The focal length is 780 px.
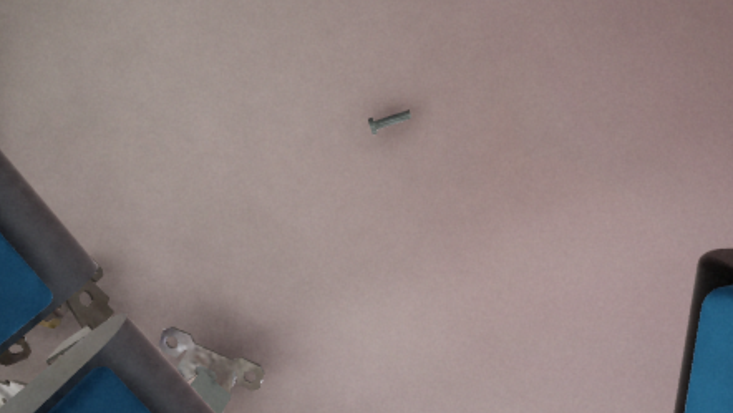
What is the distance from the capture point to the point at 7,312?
8.1 centimetres

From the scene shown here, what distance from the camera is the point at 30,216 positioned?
3.40 inches

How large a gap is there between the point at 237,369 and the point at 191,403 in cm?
14.3

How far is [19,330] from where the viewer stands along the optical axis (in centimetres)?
8.4

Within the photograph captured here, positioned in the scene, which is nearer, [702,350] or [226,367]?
[702,350]

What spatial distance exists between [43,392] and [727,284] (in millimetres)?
78

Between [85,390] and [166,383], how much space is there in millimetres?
11

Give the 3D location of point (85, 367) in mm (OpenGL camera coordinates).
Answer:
(-32, -18, -89)

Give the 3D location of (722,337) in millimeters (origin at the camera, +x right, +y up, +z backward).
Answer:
(37, -14, -82)

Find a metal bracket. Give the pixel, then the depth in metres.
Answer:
(228, 369), 0.237 metres

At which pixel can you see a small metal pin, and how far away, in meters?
(392, 120), 0.230 meters

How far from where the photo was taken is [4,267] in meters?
0.08

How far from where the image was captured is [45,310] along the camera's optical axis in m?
0.09

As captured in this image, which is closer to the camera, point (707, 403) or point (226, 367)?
point (707, 403)

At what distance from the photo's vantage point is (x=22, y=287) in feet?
0.27

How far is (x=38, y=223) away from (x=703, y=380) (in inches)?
2.95

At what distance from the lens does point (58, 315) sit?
0.732 ft

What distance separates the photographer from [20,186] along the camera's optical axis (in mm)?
87
